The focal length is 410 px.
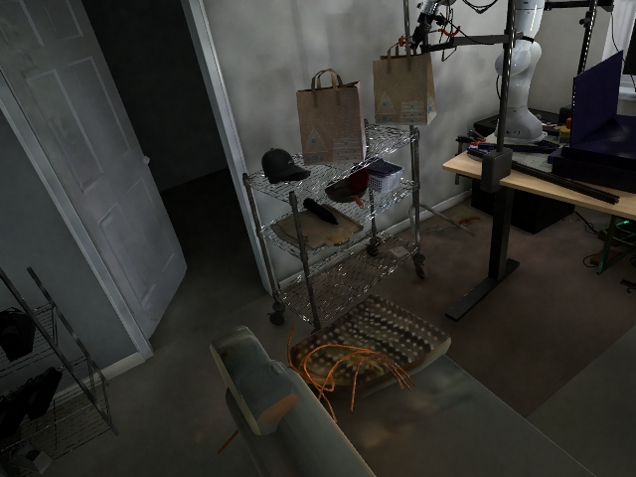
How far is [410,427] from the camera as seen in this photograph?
1.402m

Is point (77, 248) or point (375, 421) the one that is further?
point (77, 248)

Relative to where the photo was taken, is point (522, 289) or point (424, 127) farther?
point (424, 127)

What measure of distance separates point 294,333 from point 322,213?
2.660 feet

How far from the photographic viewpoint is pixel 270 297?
111.33 inches

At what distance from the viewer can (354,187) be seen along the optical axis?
95.67 inches

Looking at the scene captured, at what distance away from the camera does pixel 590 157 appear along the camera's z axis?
4.984ft

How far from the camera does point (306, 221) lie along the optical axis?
218.5cm

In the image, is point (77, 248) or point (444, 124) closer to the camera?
point (77, 248)

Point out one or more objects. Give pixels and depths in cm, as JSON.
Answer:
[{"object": "black baseball cap", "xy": [272, 165], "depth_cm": 187.7}, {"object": "laptop", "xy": [588, 138], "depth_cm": 159.8}, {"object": "wire rack", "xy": [278, 309], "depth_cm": 246.8}, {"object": "brown gift bag", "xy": [341, 120], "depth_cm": 196.0}]

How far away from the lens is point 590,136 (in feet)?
5.280

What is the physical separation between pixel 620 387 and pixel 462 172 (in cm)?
124.1

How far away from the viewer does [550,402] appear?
1.895 m

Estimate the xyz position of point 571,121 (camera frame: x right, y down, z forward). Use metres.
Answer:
(0.932, -0.429, 1.514)

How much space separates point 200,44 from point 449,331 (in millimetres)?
1994

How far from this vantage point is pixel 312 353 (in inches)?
58.95

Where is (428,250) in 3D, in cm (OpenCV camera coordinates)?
(80.4, 9.0, 299.3)

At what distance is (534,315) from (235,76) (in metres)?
2.098
